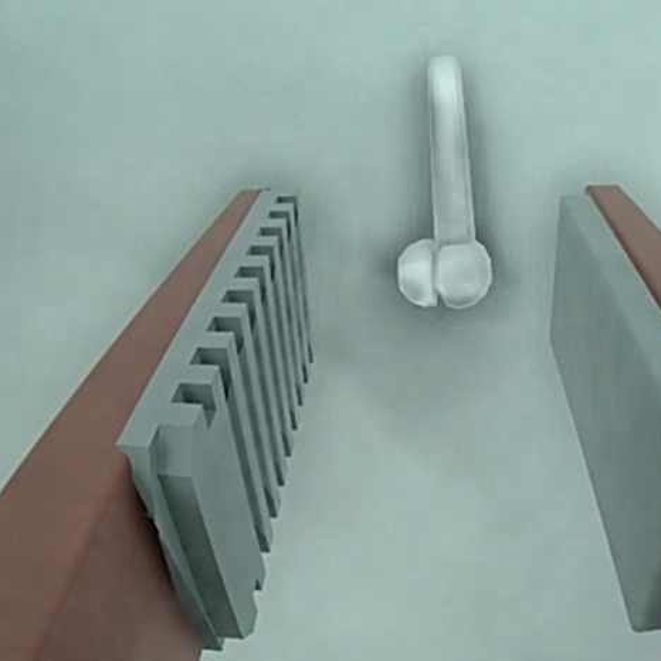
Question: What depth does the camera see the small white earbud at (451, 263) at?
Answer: I'd estimate 7.6 centimeters.

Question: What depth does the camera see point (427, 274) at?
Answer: I'd estimate 7.7 centimeters.

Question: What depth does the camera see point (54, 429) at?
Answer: I'd estimate 3.9 centimeters.

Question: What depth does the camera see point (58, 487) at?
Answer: I'd estimate 3.4 centimeters.

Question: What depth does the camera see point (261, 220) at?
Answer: I'd estimate 6.3 centimeters.

